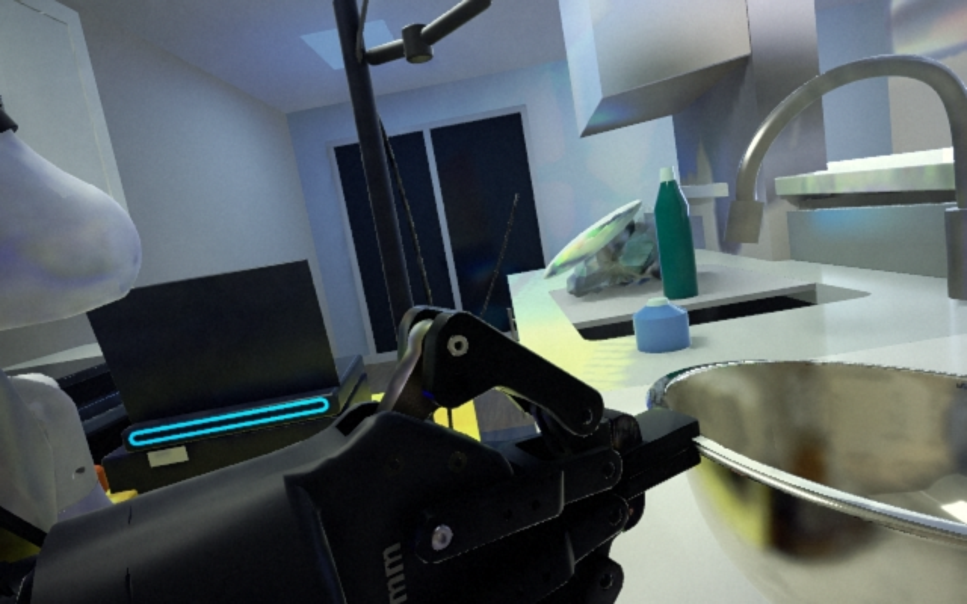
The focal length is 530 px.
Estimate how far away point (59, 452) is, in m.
0.400
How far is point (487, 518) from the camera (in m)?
0.129
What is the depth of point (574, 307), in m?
1.089
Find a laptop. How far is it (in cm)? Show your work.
Position in the image: (209, 342)
Endpoints: (110, 374), (327, 334)
Apparent size = √((327 − 110)² + (374 − 334)²) = 221 px
Physical size ≈ 34.6 cm
Distance from the camera = focal length × physical size / apparent size = 530 × 34.6 / 221 = 83.0 cm
